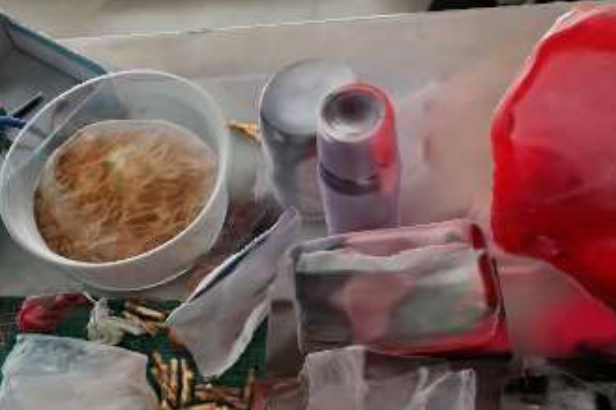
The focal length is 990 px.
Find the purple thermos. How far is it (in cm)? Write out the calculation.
Location: (369, 197)
Endpoints: (322, 195), (400, 184)
Size in the image = sqrt((400 - 322)^2 + (195 - 184)^2) = 79 px
Actual size: about 6.5 cm
Depth = focal length * actual size / size in the image = 990 * 6.5 / 79 = 81.5 cm
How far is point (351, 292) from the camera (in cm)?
80.1
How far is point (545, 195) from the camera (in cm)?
88.0
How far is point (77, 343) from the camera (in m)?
0.970
